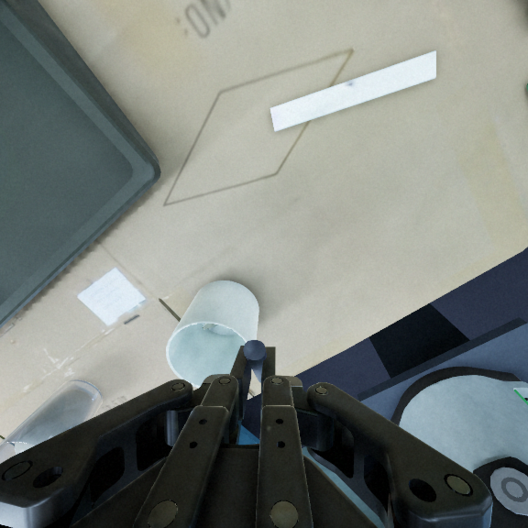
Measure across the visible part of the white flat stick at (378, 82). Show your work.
Actual size: about 14.9 cm
Opposite edges: (272, 118), (436, 64)
Size in the image = sqrt((436 - 272)^2 + (118 - 64)^2) = 173 px
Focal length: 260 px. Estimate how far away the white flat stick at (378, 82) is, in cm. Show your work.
Distance = focal length * actual size / size in the image = 260 * 14.9 / 173 = 22.4 cm
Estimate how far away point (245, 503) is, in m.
0.062
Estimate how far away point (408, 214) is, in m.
0.276
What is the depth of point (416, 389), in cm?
33.5
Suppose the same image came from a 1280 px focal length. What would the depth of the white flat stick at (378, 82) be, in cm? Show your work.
Distance = focal length * actual size / size in the image = 1280 * 14.9 / 173 = 110.2 cm
